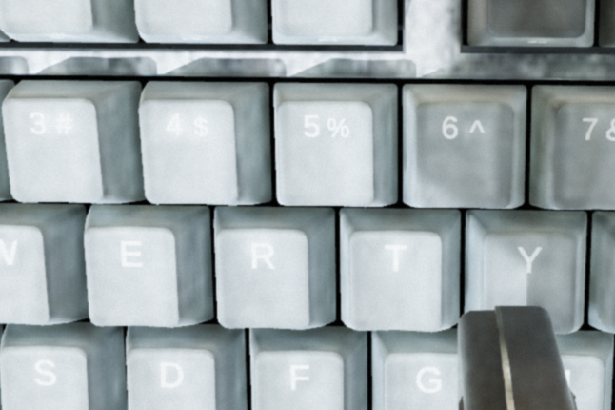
<question>The spot at (585, 122) on the left side of the tool? Return JSON.</question>
<answer>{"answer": false}</answer>
